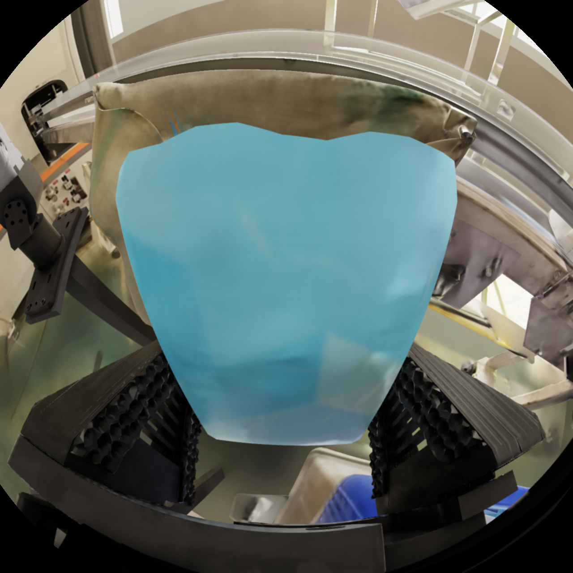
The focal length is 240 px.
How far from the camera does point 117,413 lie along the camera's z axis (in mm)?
36

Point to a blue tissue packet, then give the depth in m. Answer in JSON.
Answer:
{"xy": [318, 280], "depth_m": 0.042}

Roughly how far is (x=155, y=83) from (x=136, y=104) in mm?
101

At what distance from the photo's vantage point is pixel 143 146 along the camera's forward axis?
31.5 centimetres

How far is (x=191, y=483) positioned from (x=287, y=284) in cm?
8.4

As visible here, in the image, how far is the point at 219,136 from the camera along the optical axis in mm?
30

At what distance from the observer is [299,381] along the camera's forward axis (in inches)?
2.26

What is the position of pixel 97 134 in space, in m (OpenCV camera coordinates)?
(-0.395, -0.319, 0.317)

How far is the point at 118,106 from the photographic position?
337 mm

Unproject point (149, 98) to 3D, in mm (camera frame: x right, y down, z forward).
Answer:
(-263, -361, 306)

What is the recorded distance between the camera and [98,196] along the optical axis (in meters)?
0.33

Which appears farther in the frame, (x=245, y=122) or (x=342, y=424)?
(x=245, y=122)

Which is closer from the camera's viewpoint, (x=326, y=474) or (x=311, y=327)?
(x=311, y=327)

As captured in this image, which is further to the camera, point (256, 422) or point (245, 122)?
point (245, 122)

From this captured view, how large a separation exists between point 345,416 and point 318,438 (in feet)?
0.06

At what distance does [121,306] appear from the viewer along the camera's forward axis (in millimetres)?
428

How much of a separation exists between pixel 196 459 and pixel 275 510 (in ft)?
2.77

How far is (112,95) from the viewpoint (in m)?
0.32
